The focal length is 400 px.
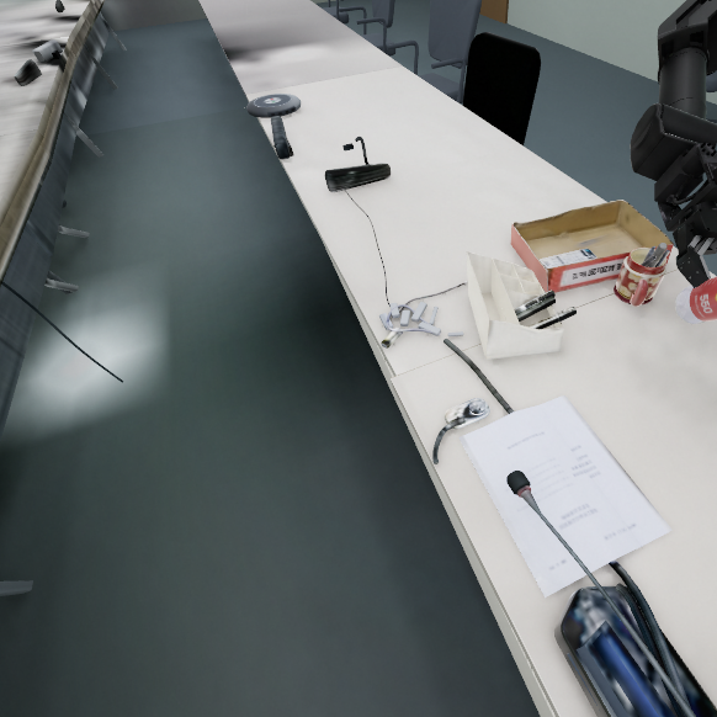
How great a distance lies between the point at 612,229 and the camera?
97.3 centimetres

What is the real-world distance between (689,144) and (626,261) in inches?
11.21

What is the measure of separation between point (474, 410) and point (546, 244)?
589 mm

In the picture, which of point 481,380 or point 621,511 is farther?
point 481,380

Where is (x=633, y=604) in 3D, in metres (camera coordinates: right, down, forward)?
(0.389, 0.327, 0.417)

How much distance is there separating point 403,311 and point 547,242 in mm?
475

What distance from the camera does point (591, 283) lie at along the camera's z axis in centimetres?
85.5

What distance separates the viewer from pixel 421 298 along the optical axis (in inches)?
37.52

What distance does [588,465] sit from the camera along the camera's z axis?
57.6cm

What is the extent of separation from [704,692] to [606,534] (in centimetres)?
20.2

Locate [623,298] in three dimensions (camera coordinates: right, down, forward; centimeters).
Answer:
(67.6, -13.6, 79.8)

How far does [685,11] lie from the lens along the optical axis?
61.4 centimetres

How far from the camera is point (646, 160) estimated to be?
0.585 m

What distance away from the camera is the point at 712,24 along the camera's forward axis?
59.5 cm

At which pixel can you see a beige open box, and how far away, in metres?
(493, 282), 0.872 metres

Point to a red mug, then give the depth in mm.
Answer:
(633, 276), 750 mm

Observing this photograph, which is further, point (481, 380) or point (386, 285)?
point (386, 285)

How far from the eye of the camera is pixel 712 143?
0.545 meters
